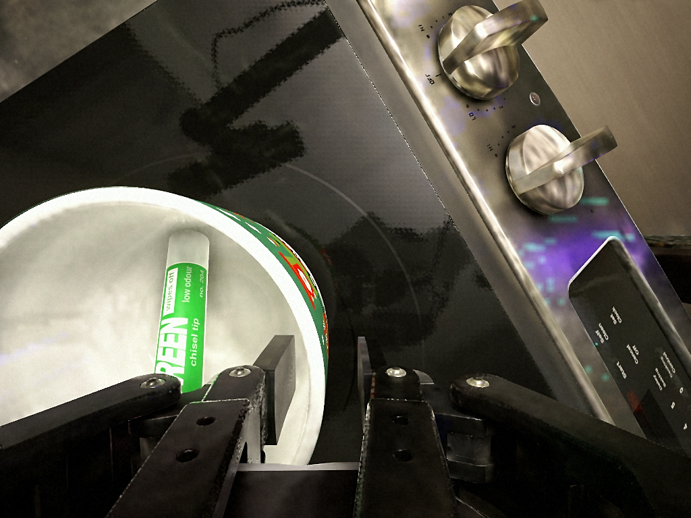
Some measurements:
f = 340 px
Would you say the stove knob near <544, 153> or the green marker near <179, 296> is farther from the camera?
The stove knob.

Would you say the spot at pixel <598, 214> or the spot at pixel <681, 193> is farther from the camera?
The spot at pixel <681, 193>.

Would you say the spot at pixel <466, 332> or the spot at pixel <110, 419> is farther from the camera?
The spot at pixel <466, 332>.

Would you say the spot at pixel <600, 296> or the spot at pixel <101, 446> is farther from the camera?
The spot at pixel <600, 296>.

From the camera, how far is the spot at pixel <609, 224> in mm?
227 millimetres.

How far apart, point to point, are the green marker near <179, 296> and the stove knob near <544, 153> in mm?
197 millimetres.

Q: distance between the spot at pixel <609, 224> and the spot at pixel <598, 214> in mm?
12 millimetres.

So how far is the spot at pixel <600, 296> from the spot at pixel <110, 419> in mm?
264 millimetres.

